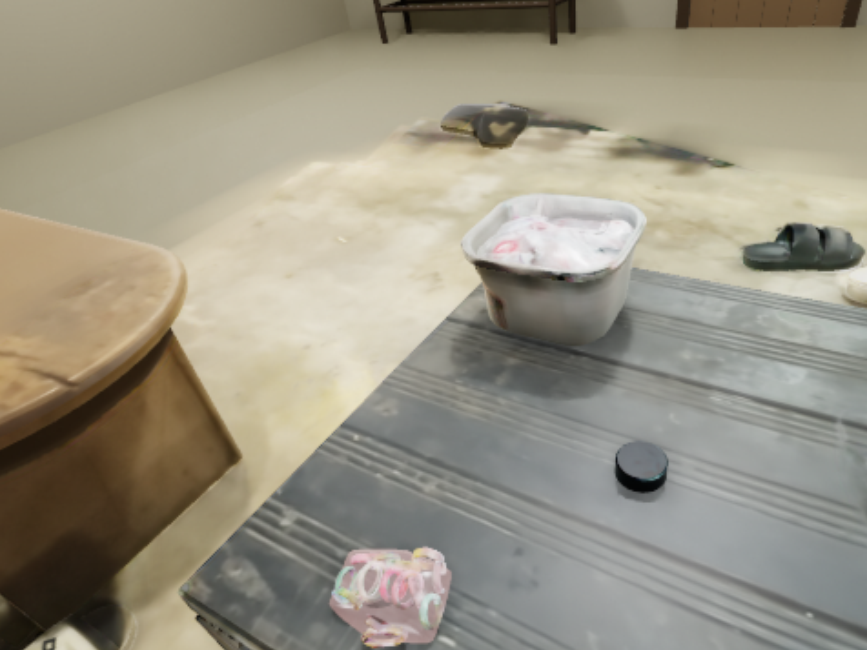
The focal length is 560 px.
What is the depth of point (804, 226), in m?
1.298
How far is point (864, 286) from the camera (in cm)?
118.4
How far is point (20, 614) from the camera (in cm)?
78.0
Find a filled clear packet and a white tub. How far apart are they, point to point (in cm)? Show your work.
Filled clear packet: pixel (405, 610), depth ~ 32.2 cm
White tub: pixel (576, 315), depth ~ 48.4 cm
Gap in the image plane ~ 21.7 cm
Depth gap = 48.4 - 32.2 = 16.2 cm
Straight-line distance = sqrt(gap in the image plane**2 + depth gap**2) = sqrt(21.7**2 + 16.2**2) = 27.1 cm
